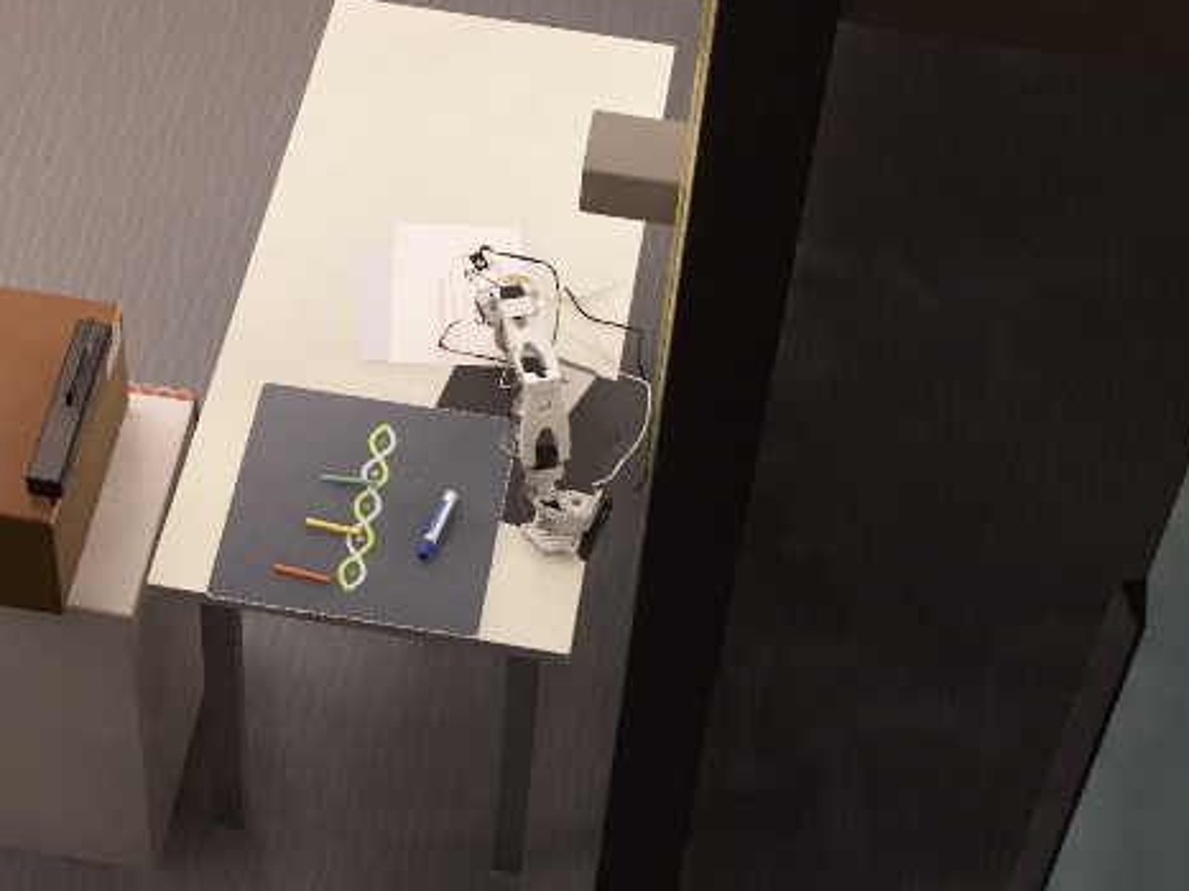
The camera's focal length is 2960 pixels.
how wide the dark grey mat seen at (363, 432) is? Measure in meters.
About 0.39 metres.

